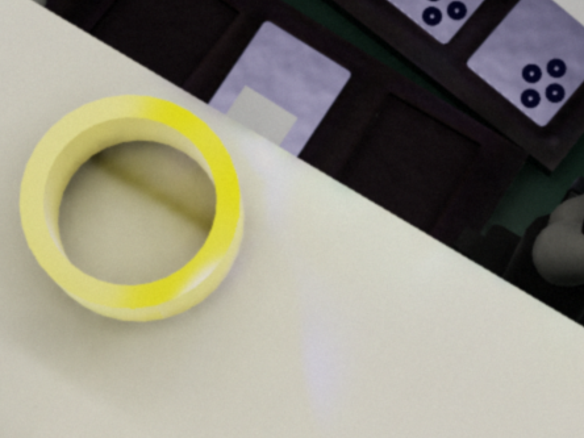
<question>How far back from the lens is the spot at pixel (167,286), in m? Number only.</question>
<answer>0.76</answer>
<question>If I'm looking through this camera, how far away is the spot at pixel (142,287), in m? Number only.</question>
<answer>0.76</answer>
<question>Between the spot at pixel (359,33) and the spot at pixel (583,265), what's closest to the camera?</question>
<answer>spot at pixel (583,265)</answer>
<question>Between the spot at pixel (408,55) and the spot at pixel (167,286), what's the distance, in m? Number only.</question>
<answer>0.55</answer>
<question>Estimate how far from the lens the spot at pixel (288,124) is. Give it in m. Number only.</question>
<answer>1.26</answer>
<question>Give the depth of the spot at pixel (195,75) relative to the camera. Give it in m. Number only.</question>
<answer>1.26</answer>
